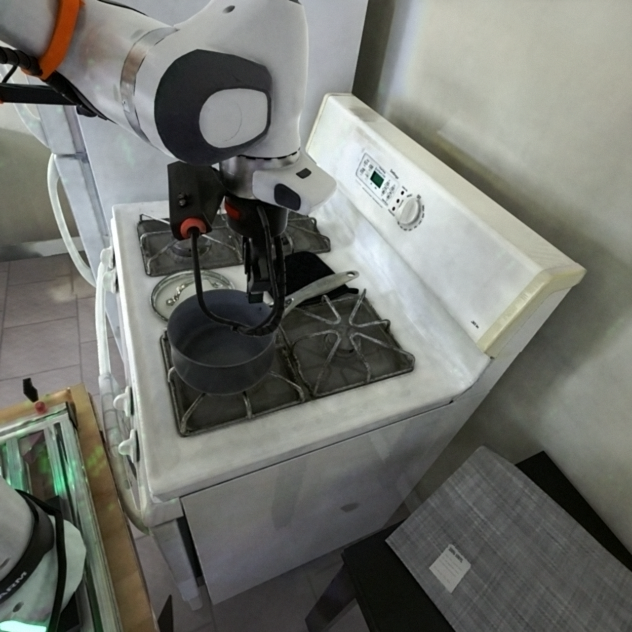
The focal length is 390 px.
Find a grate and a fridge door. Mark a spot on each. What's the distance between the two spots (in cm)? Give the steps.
Grate: pixel (182, 426), depth ≈ 58.7 cm
Fridge door: pixel (97, 240), depth ≈ 107.0 cm
Offset in the image plane ≈ 54.5 cm
Depth offset = 107.0 - 58.7 = 48.3 cm
Straight-line distance = √(offset in the image plane² + depth offset²) = √(54.5² + 48.3²) = 72.8 cm
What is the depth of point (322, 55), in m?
0.970
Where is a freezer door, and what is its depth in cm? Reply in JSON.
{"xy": [55, 119], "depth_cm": 84.8}
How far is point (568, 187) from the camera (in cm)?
71.4
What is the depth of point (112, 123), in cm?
89.5
